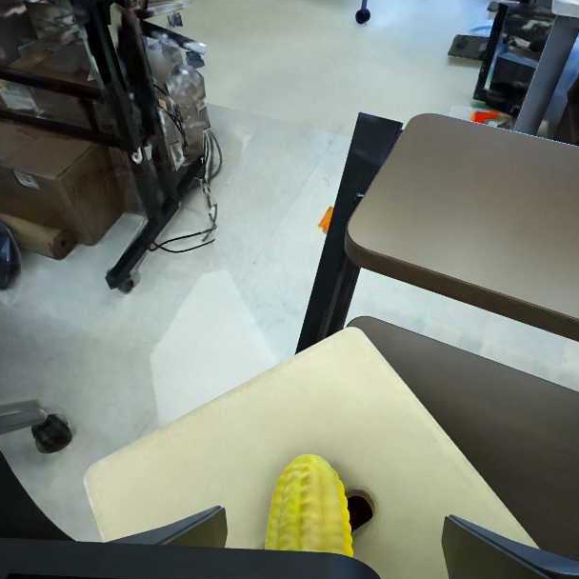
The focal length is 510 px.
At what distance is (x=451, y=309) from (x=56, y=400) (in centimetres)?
95.2

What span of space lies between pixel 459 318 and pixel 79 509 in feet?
3.065

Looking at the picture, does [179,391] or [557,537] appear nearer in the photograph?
[557,537]

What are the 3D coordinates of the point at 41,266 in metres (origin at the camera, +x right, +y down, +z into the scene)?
(-0.672, -0.063, 1.382)

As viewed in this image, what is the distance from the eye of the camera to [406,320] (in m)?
1.247

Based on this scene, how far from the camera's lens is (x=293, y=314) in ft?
4.149

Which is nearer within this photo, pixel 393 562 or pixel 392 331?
pixel 393 562

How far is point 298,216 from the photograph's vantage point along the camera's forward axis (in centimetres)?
148.2

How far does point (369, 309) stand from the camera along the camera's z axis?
1.269 metres

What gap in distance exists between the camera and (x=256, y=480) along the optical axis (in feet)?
0.719

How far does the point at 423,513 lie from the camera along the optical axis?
0.208m

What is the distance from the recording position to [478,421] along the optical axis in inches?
13.74

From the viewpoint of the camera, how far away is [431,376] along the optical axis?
14.62 inches

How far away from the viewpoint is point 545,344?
1196 millimetres

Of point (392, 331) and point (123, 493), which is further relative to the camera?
point (392, 331)

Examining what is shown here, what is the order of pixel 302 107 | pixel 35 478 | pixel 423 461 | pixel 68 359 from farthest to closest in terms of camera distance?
pixel 302 107 > pixel 68 359 > pixel 35 478 > pixel 423 461

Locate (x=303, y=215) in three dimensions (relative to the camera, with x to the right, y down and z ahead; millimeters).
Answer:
(41, -216, 1484)

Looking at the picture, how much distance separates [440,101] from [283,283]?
1.019 metres

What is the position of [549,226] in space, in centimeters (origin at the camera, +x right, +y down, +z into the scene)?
(14.7, -3.6, 28.6)

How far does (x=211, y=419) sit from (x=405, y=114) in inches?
69.22

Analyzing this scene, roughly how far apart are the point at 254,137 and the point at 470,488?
5.378 feet

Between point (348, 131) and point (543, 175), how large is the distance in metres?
1.499

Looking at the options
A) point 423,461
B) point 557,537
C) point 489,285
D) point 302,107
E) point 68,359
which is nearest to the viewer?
point 423,461
